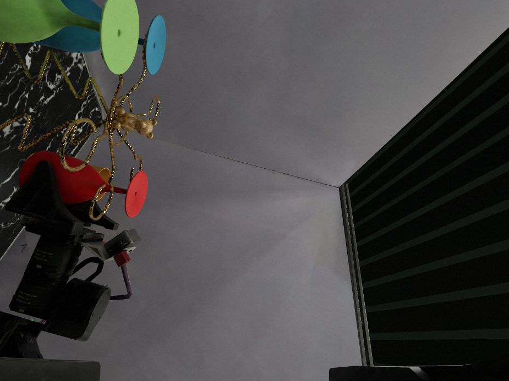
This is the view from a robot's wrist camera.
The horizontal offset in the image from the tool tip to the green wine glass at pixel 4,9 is 186mm to the left.
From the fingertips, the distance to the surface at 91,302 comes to 329mm.
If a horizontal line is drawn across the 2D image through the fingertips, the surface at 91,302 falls above it.
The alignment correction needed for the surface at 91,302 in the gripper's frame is 184mm to the left and 128mm down.
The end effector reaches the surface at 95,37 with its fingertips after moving 169mm to the left, 233mm up and 243mm forward.
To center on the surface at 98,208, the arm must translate left.
